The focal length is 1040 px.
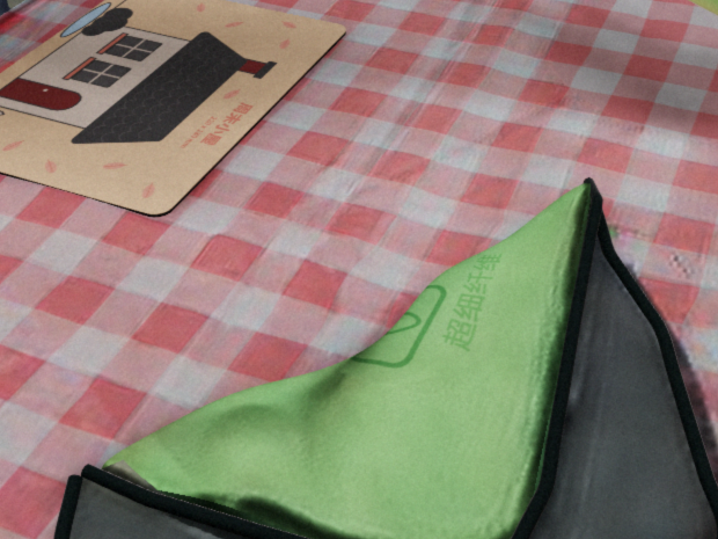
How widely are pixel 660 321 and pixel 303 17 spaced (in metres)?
0.421

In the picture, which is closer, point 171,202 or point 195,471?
point 195,471

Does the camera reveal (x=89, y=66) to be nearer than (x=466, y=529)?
No

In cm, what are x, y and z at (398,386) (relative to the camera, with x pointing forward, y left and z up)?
(49.6, -1.9, -5.6)

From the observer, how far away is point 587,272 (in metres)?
0.538

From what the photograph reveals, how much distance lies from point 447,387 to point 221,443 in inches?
4.26

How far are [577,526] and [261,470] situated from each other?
140 mm

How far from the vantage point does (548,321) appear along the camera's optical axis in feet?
1.707

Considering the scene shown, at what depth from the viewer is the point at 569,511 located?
454 millimetres

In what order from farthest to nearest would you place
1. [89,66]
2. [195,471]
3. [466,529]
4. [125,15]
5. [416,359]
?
[125,15] > [89,66] > [416,359] > [195,471] > [466,529]

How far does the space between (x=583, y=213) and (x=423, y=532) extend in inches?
8.47

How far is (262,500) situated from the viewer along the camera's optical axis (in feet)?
1.484

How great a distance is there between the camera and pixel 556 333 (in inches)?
20.31

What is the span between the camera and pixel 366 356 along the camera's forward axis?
1.691ft

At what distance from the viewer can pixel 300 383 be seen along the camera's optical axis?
1.665 feet

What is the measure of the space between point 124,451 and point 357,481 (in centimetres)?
11.1

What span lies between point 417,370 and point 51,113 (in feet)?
1.180

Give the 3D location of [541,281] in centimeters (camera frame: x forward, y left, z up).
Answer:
(53.8, -9.5, -0.6)

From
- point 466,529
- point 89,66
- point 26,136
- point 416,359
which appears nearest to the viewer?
point 466,529

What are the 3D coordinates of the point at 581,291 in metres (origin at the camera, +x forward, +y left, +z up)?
(0.529, -0.115, -0.011)

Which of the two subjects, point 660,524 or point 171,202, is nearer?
point 660,524

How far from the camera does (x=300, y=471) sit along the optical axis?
463 millimetres

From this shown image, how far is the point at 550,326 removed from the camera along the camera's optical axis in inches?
20.42
